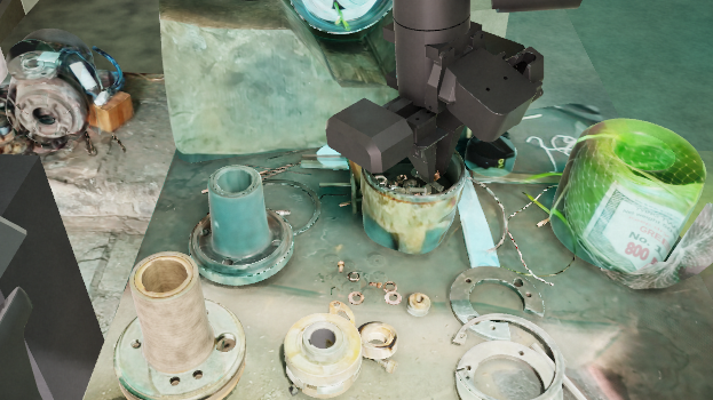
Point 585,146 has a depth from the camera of 57.4 cm.
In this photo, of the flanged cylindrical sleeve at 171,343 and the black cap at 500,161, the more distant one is the black cap.
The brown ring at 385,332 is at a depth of 52.4 cm.
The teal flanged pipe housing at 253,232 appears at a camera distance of 55.4 cm.
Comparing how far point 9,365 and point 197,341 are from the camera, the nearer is point 9,365.
